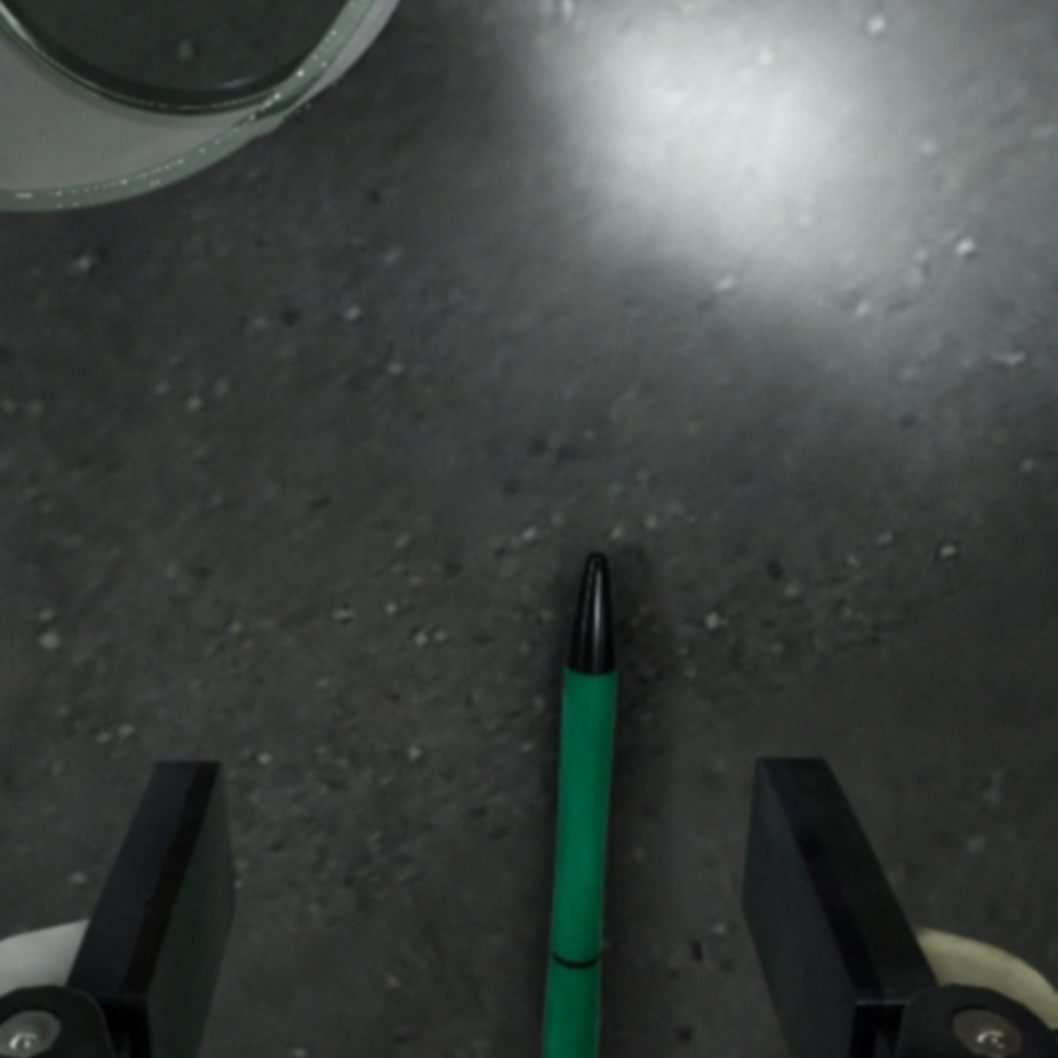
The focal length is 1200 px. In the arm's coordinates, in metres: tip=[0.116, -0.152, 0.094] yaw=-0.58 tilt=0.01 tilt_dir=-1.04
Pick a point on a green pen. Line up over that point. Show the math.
Green pen: pixel (584, 926)
Going straight down, the gripper lands at: (474, 528)
Error right in the picture ≈ 0.022 m
Error up in the picture ≈ -0.081 m
Picture right, in the arm's axes = (cos(yaw), sin(yaw)) = (cos(-0.58), sin(-0.58)) = (0.836, -0.548)
Picture up, in the arm's axes = (-sin(yaw), cos(yaw)) = (0.548, 0.836)
Move = error right × picture right + error up × picture up = 0.022 × (0.836, -0.548) + (-0.081) × (0.548, 0.836) = (-0.026, -0.080) m
Goal = tip + move = (0.116, -0.152) + (-0.026, -0.080) = (0.090, -0.232) m
Length of the move = √((-0.026)² + (-0.080)²) = 0.084 m
Lined up before moving (within 0.02 m)? 0.084 ≥ 0.02, so no
